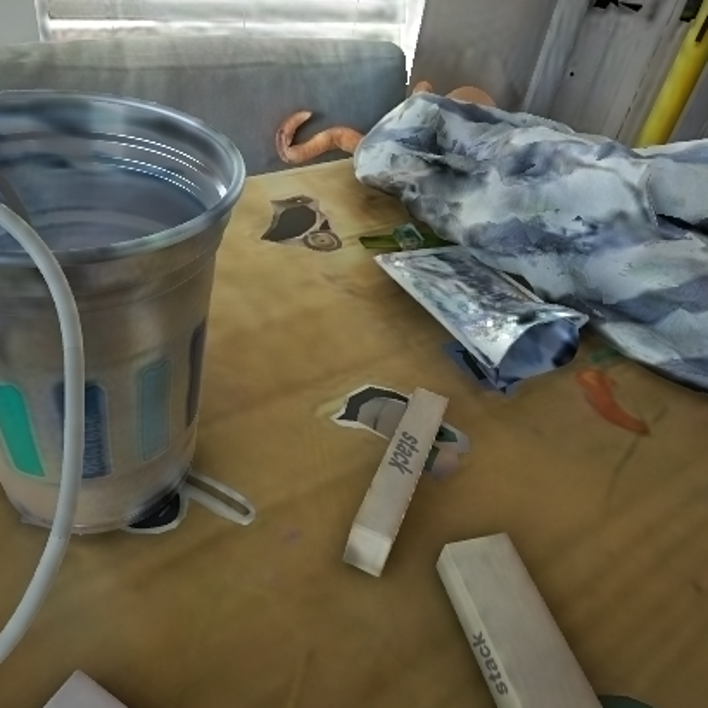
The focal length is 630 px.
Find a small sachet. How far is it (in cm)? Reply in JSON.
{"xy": [520, 327], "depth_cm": 28.4}
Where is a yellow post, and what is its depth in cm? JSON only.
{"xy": [679, 88], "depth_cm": 138.3}
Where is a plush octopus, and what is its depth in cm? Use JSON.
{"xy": [330, 137], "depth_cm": 121.1}
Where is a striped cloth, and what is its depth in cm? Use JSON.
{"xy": [655, 214], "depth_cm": 31.2}
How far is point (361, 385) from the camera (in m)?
0.294
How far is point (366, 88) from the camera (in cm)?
127.9
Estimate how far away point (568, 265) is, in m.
0.350
